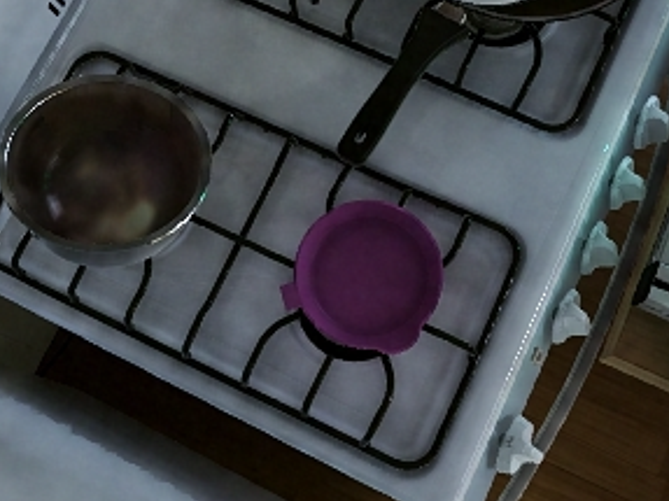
### Would you say the purple bowl @ (378, 294) is behind the long curved bar @ (635, 243), depth-wise, from the camera's view? Reply YES or NO.
NO

### Need the closer of the surface at (649, 182) and the small steel mixing bowl @ (117, 171) to the camera.
the small steel mixing bowl @ (117, 171)

### what depth is the surface at (493, 415) at
I need it in mm.
about 925 mm

### How far off is the surface at (129, 168) from whoever took this picture, in mm?
about 940 mm

### From where this photo was taken, how far away is the surface at (439, 180), in mm?
about 962 mm

### Give the depth of the surface at (446, 187) relative to the camera. I need it in mm.
about 961 mm

### What's the camera's distance to the surface at (229, 36), in mm?
about 990 mm

